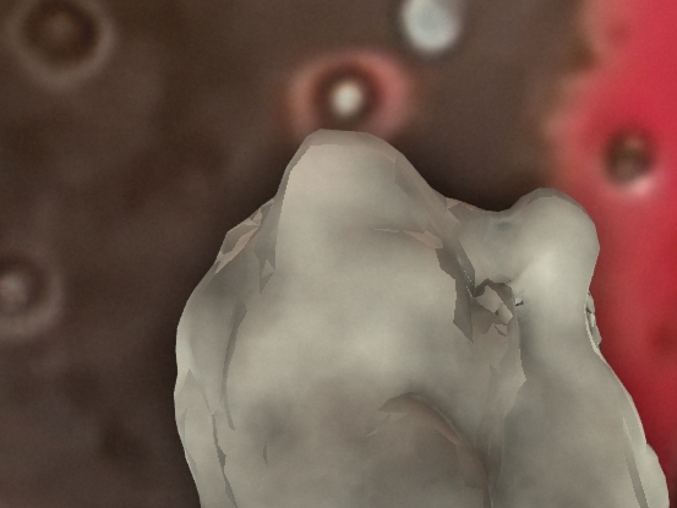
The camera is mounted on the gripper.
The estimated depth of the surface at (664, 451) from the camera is 0.120 metres.
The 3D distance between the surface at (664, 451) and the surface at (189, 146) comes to 0.091 metres.
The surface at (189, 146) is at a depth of 0.126 metres.
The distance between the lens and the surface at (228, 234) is 0.112 metres.
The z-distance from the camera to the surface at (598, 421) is 0.104 metres.
